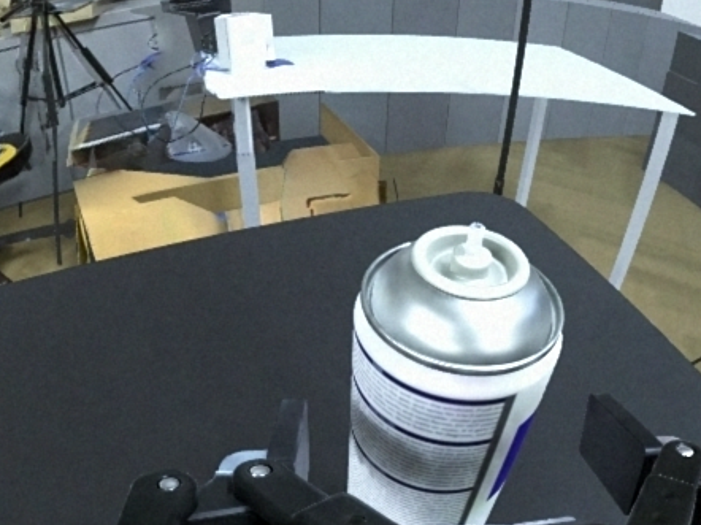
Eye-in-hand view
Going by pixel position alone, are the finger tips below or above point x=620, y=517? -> above
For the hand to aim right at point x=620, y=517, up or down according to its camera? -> down
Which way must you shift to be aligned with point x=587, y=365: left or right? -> right
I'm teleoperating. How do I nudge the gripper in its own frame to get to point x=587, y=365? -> right 5.6 inches, then down 2.3 inches, then forward 7.0 inches
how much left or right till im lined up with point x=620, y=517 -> right 5.0 inches
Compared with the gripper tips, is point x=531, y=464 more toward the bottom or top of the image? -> bottom
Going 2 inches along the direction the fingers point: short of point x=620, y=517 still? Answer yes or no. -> yes
